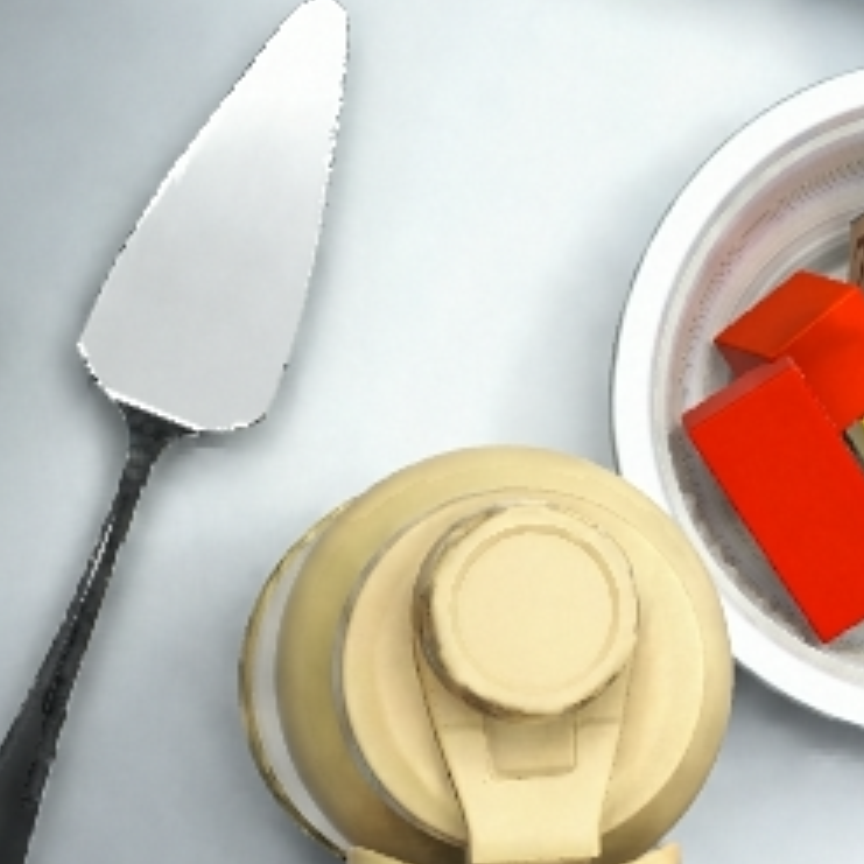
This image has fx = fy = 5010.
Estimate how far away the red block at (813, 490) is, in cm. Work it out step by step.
Physical span ≈ 2.8 cm
Edges: (751, 531), (856, 464)
Apparent span = √((856 − 751)² + (531 − 464)²) = 125 px
Distance = focal length × physical span / apparent span = 5010 × 2.8 / 125 = 112.2 cm
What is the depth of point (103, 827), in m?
1.164
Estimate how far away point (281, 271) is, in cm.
116.3
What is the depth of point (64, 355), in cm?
116.7
